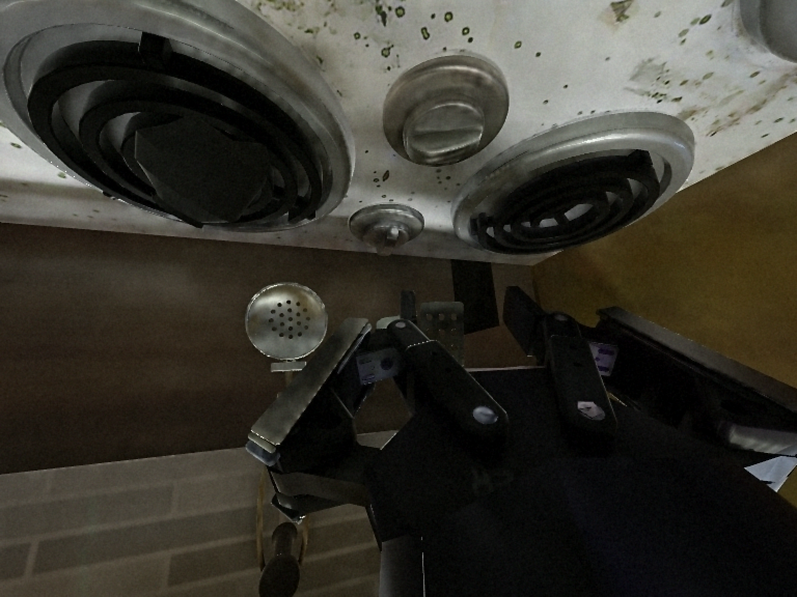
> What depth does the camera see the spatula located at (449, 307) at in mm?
193 mm
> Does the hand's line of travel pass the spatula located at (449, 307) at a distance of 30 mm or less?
yep
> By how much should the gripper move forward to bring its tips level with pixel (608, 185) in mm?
12 mm
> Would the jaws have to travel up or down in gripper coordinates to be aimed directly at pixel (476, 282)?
down
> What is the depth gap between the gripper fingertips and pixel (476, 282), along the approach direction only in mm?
116 mm
